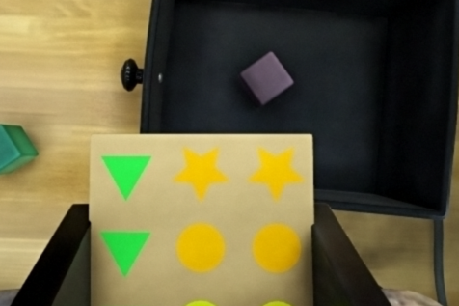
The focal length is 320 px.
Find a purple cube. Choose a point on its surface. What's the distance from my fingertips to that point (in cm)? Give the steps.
Where the fingertips would meet: pixel (200, 224), depth ≈ 9.4 cm
Purple cube: pixel (264, 89), depth ≈ 20.3 cm
Ahead = object depth - fingertip depth = 20.3 - 9.4 = 10.9 cm
Right of the fingertips ≈ 4.0 cm
Down from the fingertips ≈ -5.3 cm
Total distance = √(ahead² + right² + down²) = √(10.9² + 4.0² + (-5.3)²) = 12.8 cm
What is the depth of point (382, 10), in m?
0.221
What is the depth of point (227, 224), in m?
0.079
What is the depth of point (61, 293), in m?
0.062
